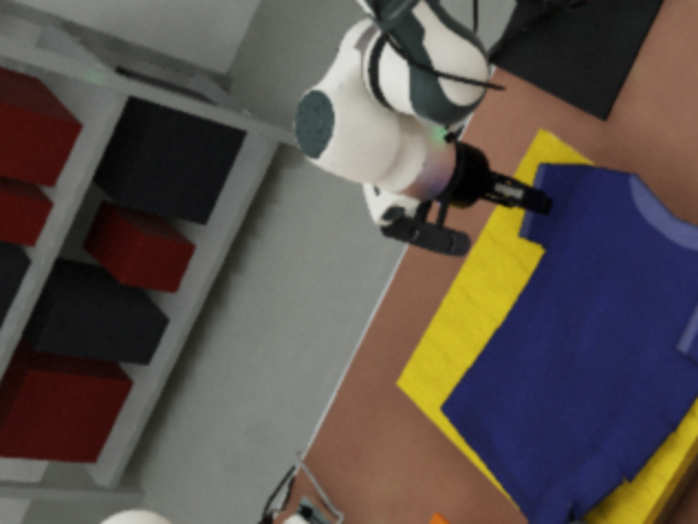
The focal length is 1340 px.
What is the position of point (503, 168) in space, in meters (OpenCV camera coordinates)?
(0.209, -0.127, 1.814)

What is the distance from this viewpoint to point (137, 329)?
328.4 centimetres

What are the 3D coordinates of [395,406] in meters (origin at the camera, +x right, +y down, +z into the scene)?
(0.065, 0.201, 1.884)

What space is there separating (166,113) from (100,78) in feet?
0.92

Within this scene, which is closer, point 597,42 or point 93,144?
point 597,42

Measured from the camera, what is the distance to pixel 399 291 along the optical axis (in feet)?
6.29

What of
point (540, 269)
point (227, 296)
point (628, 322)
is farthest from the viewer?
point (227, 296)

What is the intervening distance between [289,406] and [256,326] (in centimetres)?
23.7

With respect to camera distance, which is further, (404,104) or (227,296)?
(227,296)

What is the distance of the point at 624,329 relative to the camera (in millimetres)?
1523

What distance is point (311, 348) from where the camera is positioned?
3111 millimetres

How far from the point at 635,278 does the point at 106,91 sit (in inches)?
66.10

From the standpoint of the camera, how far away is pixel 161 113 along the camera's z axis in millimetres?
3081

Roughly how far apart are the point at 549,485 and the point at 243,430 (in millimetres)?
1744

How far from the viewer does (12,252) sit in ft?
9.86

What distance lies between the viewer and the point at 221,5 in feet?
11.24

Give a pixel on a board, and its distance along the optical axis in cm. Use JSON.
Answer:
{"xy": [426, 379], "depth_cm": 174.1}

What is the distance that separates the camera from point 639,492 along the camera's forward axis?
4.847ft
